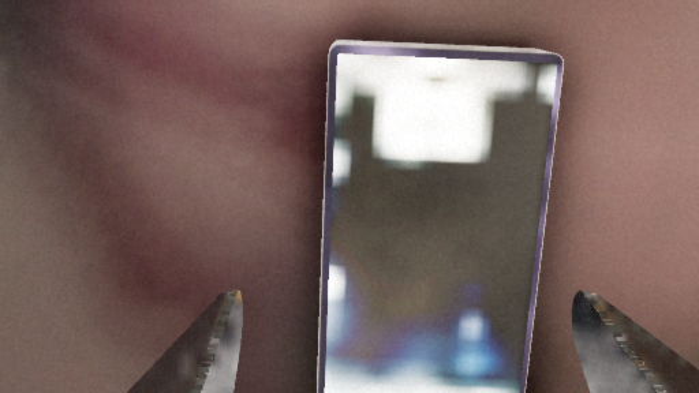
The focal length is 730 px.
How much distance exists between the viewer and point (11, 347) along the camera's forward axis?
19.9cm

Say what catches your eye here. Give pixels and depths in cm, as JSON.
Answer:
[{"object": "flat case", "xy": [445, 214], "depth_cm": 16.7}]

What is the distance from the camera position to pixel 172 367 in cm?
8.0

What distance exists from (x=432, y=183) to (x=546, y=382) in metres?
0.075

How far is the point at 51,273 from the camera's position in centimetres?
19.3

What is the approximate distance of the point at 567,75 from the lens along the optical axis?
18.0 centimetres

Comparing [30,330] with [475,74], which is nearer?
[475,74]

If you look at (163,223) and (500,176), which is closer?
(500,176)

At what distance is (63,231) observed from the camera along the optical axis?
0.190 meters

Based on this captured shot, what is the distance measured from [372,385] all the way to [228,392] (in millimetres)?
91

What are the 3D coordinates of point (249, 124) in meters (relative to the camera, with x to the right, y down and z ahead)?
(-0.025, -0.018, 0.183)

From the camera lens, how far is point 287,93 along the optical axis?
18.1 cm

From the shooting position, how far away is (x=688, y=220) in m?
0.190

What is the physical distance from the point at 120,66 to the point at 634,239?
0.138 meters

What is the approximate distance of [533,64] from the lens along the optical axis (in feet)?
0.520

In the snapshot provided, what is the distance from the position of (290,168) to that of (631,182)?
8.7 centimetres

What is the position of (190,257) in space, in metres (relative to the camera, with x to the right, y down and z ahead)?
(-0.042, 0.016, 0.192)
